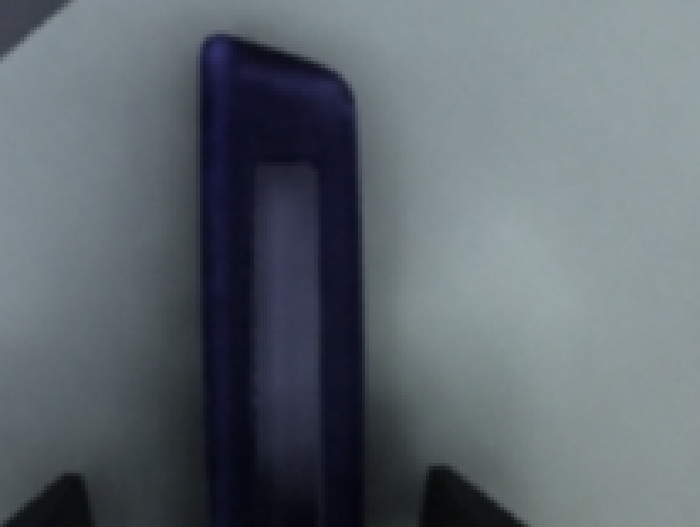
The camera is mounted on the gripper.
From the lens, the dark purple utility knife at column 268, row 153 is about 9.9 centimeters away.
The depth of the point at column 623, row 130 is 12.1 centimeters.
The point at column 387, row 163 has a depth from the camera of 11.5 centimeters.
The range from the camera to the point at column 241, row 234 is 9.9 centimeters.
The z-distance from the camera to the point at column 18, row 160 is 10.6 centimeters.
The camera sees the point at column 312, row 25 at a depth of 11.3 centimeters.
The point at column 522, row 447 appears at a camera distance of 11.9 centimeters.
